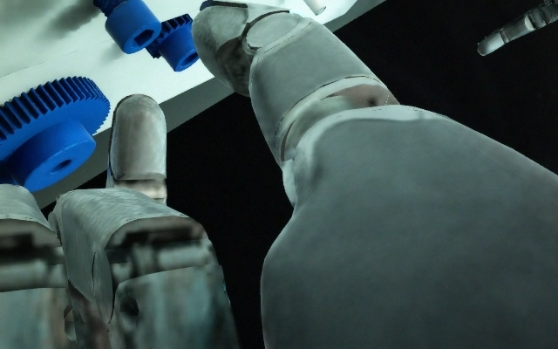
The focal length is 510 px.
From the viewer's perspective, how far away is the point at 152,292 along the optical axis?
6.2 cm

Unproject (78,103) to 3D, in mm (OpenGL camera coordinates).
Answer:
(-75, 27, -192)

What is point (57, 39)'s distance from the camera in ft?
0.45

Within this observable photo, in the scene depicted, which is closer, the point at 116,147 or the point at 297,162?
the point at 297,162

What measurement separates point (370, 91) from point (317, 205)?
3.0 cm

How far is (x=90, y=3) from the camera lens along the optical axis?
5.28 inches

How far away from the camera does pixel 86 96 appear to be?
194 millimetres

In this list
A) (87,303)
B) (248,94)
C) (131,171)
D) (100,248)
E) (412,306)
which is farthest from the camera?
(131,171)

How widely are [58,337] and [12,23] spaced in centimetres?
9.5

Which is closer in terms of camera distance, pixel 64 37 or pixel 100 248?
pixel 100 248

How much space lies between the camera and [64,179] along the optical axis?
320 millimetres

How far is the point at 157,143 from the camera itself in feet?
0.46

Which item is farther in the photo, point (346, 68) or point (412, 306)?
point (346, 68)

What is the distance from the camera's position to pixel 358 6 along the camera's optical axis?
0.49 meters

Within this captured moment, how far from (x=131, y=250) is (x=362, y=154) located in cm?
3.3

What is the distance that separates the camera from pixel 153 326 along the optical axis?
0.197 ft

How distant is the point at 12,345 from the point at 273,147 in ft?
0.17

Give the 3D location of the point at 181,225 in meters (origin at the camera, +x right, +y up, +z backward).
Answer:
(-0.014, -0.007, -0.072)

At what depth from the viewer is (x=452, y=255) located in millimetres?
47

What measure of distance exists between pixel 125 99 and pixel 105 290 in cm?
8.5

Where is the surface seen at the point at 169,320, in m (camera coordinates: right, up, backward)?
(-0.013, -0.017, -0.061)

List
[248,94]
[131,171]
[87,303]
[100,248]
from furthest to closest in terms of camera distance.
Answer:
1. [131,171]
2. [248,94]
3. [87,303]
4. [100,248]
